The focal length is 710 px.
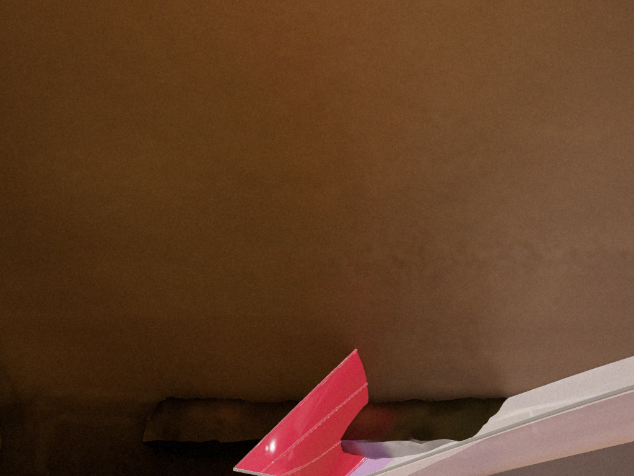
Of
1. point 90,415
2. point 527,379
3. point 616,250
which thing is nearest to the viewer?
point 616,250

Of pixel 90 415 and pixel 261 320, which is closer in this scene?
pixel 261 320

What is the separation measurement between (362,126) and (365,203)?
23 mm

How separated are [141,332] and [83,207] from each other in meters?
0.06

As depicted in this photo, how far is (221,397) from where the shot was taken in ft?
0.71

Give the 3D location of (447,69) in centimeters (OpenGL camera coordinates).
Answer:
(2.1, 2.7, -11.3)

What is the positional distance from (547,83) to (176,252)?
101 mm

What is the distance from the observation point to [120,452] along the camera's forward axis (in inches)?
9.18

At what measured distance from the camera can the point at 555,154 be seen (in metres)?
0.13

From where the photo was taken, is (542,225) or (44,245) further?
(44,245)

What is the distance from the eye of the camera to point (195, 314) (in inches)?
7.80

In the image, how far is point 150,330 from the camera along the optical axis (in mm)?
209

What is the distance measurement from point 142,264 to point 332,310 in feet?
0.17

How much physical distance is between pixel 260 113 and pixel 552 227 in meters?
0.06

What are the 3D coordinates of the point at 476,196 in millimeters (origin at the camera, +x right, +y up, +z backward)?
(31, 8, -139)

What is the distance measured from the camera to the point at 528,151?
4.97 inches

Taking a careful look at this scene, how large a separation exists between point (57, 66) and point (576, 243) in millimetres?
106

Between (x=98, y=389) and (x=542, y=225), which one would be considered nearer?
(x=542, y=225)

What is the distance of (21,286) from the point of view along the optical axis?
0.692ft

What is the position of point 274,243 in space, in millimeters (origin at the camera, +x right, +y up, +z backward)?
(-10, -1, -165)

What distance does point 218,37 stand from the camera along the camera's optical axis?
11.4 cm

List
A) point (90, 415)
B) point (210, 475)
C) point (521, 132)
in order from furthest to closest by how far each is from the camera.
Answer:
point (90, 415)
point (210, 475)
point (521, 132)

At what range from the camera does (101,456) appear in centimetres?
23.6
